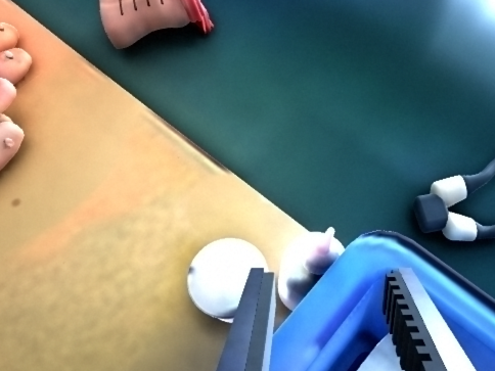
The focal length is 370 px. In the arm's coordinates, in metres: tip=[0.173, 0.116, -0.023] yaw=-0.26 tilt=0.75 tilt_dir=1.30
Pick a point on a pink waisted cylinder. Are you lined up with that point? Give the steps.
Pink waisted cylinder: pixel (175, 4)
Where the gripper would land if lowered vertically: (319, 310)
Offset right in the image ≈ -0.106 m
Offset up in the image ≈ 0.244 m
Image right, in the arm's axes = (cos(yaw), sin(yaw)) = (cos(-0.26), sin(-0.26)) = (0.966, -0.257)
Image up, in the arm's axes = (-sin(yaw), cos(yaw)) = (0.257, 0.966)
Move = offset right × image right + offset up × image up = -0.106 × (0.966, -0.257) + 0.244 × (0.257, 0.966) = (-0.040, 0.263) m
Goal = tip + move = (0.173, 0.116) + (-0.040, 0.263) = (0.133, 0.379) m
Distance to move = √((-0.040)² + 0.263²) = 0.266 m
Lined up (within 0.02 m)? 0.266 ≥ 0.02, so no
